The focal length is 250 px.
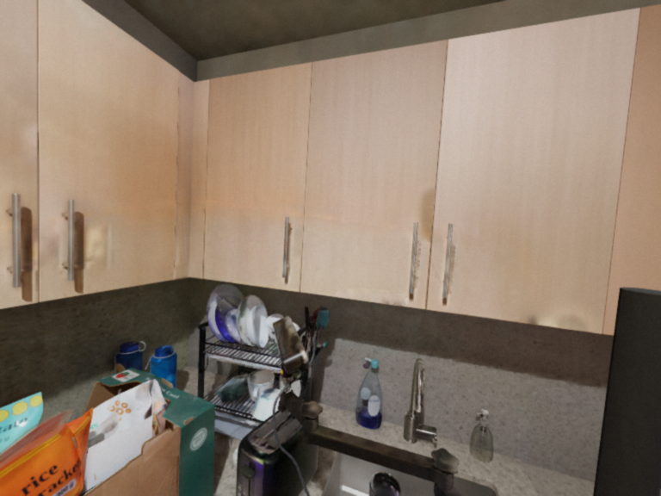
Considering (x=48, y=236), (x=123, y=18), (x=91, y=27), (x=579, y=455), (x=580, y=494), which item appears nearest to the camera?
(x=48, y=236)

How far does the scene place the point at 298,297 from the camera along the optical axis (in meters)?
1.214

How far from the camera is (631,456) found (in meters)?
0.194

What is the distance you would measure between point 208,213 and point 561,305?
1.155 meters

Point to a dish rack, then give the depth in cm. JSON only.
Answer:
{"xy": [201, 387], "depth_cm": 101.3}

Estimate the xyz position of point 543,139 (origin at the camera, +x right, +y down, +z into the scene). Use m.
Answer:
(0.547, -0.279, 0.653)

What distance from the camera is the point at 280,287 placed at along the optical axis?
35.60 inches

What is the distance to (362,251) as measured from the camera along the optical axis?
808 mm

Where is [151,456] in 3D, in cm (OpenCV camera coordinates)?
(-40.6, 47.5, 57.8)

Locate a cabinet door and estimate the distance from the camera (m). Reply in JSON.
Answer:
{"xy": [132, 243], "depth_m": 0.815}

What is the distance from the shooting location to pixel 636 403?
0.629 feet

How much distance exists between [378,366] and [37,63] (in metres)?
1.361

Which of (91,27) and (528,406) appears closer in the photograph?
(91,27)

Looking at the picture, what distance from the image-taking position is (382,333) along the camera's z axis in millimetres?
1095

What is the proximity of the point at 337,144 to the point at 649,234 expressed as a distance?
81.7 cm

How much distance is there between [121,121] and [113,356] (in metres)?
0.927

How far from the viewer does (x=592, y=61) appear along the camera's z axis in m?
0.618

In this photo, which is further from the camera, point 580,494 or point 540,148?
point 580,494

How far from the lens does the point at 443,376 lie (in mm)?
1025
